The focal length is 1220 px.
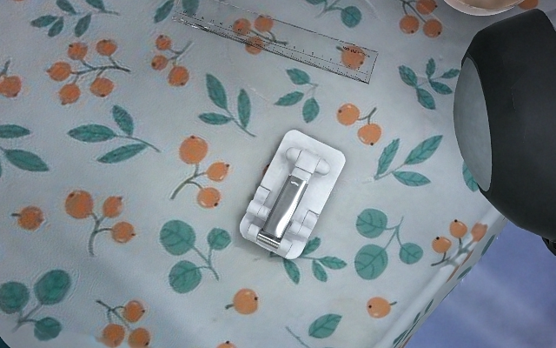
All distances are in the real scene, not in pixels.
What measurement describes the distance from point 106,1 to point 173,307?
32.9 centimetres

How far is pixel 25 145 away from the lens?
3.937 ft

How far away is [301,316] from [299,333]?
1.7cm

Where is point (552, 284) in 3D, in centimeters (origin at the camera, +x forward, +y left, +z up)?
(158.9, -35.8, -14.5)

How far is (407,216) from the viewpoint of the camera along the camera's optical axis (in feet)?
3.94

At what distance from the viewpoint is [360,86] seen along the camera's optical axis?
124.1 cm

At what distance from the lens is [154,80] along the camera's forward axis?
1.23m

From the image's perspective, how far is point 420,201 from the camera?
120.6 cm

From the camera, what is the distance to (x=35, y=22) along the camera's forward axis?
1.24m

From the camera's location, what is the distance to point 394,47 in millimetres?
1257

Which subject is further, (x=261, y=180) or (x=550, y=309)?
(x=550, y=309)

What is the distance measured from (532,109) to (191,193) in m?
0.67

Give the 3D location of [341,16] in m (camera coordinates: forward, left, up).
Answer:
(1.265, -0.066, 0.164)

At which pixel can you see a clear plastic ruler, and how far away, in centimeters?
(291, 46), 124.8 centimeters

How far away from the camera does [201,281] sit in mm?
1167

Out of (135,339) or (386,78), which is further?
(386,78)

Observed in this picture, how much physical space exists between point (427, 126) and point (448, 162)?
1.68 inches

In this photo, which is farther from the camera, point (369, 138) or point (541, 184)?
point (369, 138)
